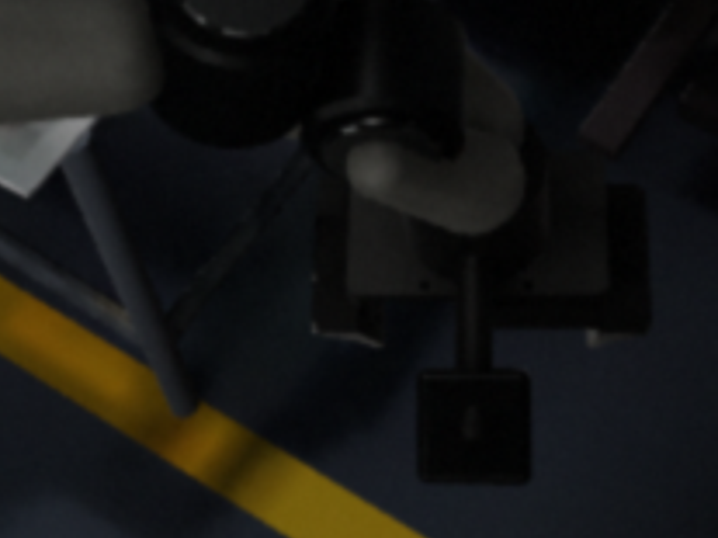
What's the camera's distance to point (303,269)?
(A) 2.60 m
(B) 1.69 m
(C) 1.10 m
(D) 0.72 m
(B)
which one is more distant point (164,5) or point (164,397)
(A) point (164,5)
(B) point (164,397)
(B)
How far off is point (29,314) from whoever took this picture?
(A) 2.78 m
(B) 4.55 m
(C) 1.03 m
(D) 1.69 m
(D)
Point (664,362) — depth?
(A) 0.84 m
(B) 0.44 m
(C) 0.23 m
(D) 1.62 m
(D)
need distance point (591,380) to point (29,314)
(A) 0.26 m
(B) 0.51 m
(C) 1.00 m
(B)
